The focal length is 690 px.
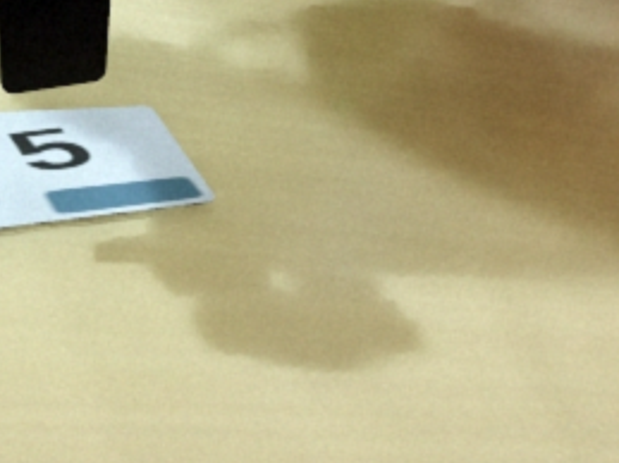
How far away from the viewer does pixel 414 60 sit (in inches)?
12.56

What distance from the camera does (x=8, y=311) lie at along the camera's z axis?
14.1 centimetres

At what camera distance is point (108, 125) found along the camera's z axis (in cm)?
20.2

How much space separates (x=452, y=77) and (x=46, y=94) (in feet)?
0.59

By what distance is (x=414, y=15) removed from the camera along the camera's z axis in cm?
36.4

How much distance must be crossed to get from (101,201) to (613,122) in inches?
9.39

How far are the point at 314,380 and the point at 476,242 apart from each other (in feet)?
0.28

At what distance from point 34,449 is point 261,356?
56 millimetres

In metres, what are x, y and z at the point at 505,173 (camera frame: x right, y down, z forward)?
(0.065, -0.021, 0.265)

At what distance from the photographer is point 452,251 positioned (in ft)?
0.71

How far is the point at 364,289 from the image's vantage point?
19.0 cm

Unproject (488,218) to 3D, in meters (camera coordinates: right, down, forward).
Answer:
(0.053, -0.005, 0.238)

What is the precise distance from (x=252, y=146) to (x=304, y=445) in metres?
0.11

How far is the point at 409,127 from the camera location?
0.882ft

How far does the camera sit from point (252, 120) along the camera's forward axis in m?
0.24

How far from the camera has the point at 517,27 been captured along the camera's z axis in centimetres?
39.4

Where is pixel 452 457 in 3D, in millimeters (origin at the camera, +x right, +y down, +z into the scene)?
(28, 47, 159)
